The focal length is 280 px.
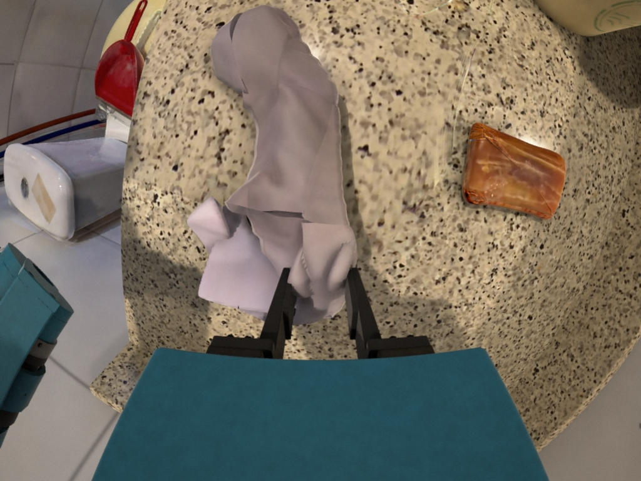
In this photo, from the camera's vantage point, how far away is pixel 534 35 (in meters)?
0.154

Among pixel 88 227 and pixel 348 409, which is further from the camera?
pixel 88 227

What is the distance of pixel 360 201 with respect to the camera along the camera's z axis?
230 mm

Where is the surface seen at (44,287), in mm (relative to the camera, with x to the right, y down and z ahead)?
(-156, 27, 100)

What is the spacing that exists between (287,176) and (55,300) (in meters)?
0.158

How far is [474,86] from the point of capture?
0.606 feet

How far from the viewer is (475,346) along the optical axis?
0.270m

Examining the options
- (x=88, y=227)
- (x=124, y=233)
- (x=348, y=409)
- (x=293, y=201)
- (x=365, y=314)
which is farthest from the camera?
(x=88, y=227)

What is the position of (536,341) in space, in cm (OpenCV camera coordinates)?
(27.4, 12.8, 26.3)

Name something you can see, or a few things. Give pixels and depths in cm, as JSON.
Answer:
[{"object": "red dustpan", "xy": [124, 68], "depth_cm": 60.0}, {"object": "lavender cloth", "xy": [280, 173], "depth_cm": 16.0}, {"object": "reddish-brown rod", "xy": [30, 129], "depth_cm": 55.6}, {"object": "dark blue rod", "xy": [71, 128], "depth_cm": 70.8}, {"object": "amber brown soap bar", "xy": [529, 178], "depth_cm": 17.8}]

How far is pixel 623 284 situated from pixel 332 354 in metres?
0.348

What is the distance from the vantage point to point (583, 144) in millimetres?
181

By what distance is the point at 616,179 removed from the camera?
18.4 centimetres

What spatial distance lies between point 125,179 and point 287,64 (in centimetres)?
21.0

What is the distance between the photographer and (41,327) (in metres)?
0.094

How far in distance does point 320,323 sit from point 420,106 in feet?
0.735

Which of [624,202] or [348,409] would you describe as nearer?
[348,409]

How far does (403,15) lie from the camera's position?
0.171 meters
